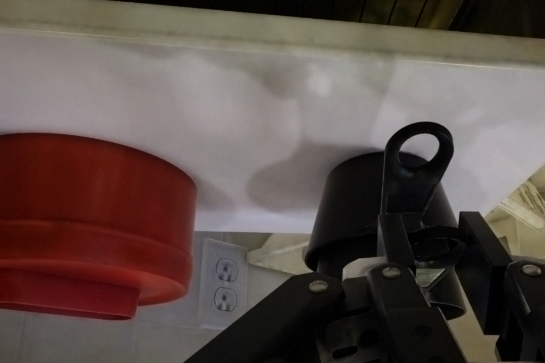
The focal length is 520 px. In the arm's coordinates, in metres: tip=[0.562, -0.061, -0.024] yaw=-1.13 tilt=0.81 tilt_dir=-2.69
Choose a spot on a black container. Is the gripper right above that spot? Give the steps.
Black container: at (339, 218)
Spot straight below the gripper: (413, 64)
Gap right in the image: about -0.028 m
Gap up in the image: about -0.071 m
Image right, in the arm's axes = (cos(yaw), sin(yaw)) = (cos(-1.13), sin(-1.13)) = (0.427, -0.904)
Image up, in the arm's axes = (-sin(yaw), cos(yaw)) = (0.904, 0.427)
Move = gap right * image right + gap up * image up = -0.028 * (0.427, -0.904) + (-0.071) * (0.904, 0.427) = (-0.076, -0.005) m
New position = tip + move = (0.562, -0.061) + (-0.076, -0.005) = (0.486, -0.066) m
Length of the move = sqrt((-0.076)^2 + (-0.005)^2) = 0.076 m
Lined up (within 0.02 m)? 0.076 >= 0.02, so no
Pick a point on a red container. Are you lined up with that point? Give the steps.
Red container: at (64, 246)
Spot straight below the gripper: (413, 64)
Gap right in the image: about -0.146 m
Gap up in the image: about -0.053 m
Image right, in the arm's axes = (cos(yaw), sin(yaw)) = (cos(-1.13), sin(-1.13)) = (0.427, -0.904)
Image up, in the arm's axes = (-sin(yaw), cos(yaw)) = (0.904, 0.427)
Move = gap right * image right + gap up * image up = -0.146 * (0.427, -0.904) + (-0.053) * (0.904, 0.427) = (-0.110, 0.109) m
New position = tip + move = (0.562, -0.061) + (-0.110, 0.109) = (0.452, 0.048) m
Length of the move = sqrt((-0.110)^2 + 0.109^2) = 0.155 m
Lined up (within 0.02 m)? 0.155 >= 0.02, so no
